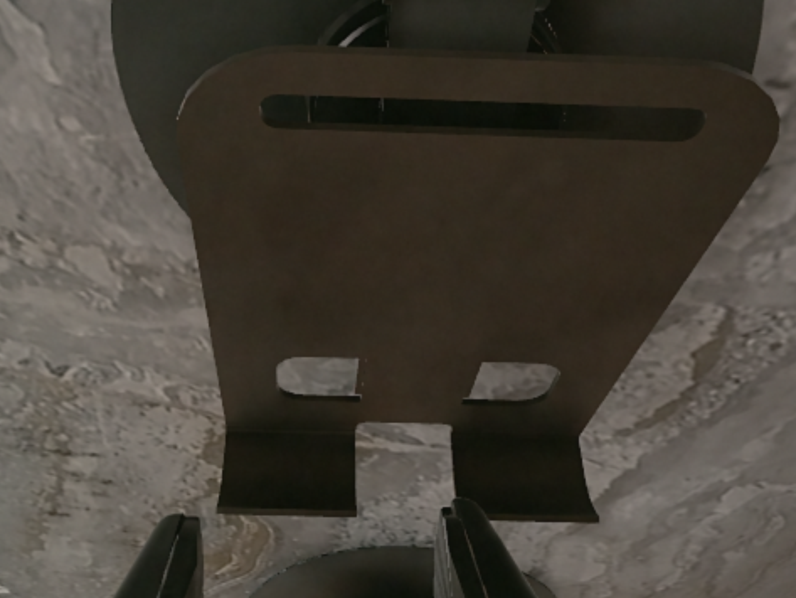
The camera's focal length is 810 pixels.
**Distance the end effector must still advance to draw level with the dark phone stand at pixel (567, 19)? In centimeters, please. Roughly is fine.**
4 cm along the approach axis.

**Is the dark phone stand at pixel (567, 19) right of the gripper or left of it?**
Right, no doubt.

**how should the end effector move to reach the surface at (9, 26), relative to itself
In centimeters, please. Roughly is fine.**
To get to the surface at (9, 26): 4 cm to the left, 5 cm up and 4 cm forward.

**how far to the surface at (675, 539) from the fingertips
In centimeters, please. Roughly is fine.**
Close to 13 cm.

**Where is the dark phone stand at pixel (567, 19) vertically relative to where my hand is pointing, in the wrist camera image? In centimeters, please. Roughly is fine.**
Target offset 5 cm up.

**How far away along the pointing direction is the surface at (751, 433) from the gripper fingertips? In centimeters, please. Roughly is fine.**
Close to 5 cm.

